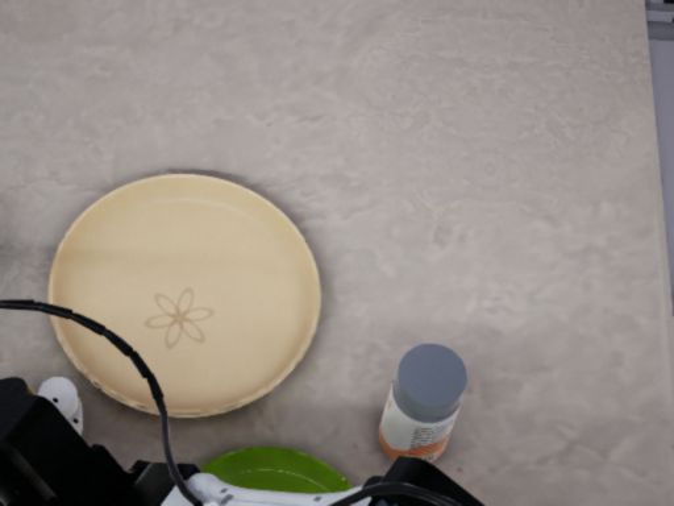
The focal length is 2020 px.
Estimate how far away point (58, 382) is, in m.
1.420
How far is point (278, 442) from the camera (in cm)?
148.0
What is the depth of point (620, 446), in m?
1.506
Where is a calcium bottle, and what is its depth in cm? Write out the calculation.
Location: (424, 386)
Opposite edges: (419, 414), (442, 345)
Apparent span = sqrt((442 - 419)^2 + (414 - 345)^2) = 73 px
Physical span: about 5.2 cm
Depth = focal length * physical span / apparent span = 2020 * 5.2 / 73 = 143.9 cm
